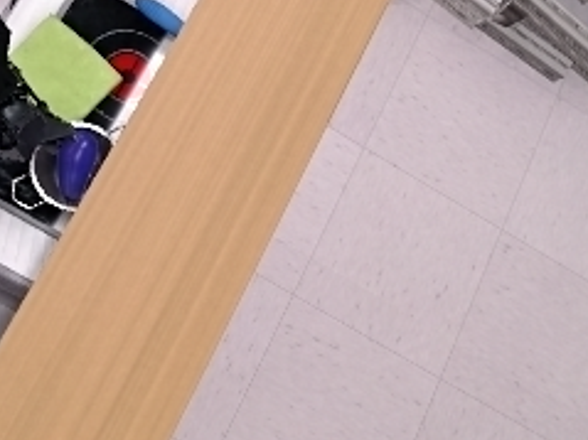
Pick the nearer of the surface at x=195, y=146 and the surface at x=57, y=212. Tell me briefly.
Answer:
Pretty sure it's the surface at x=195, y=146.
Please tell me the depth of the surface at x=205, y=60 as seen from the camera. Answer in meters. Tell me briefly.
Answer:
0.532 metres from the camera.
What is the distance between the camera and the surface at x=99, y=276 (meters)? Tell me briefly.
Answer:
Close to 0.491 metres.
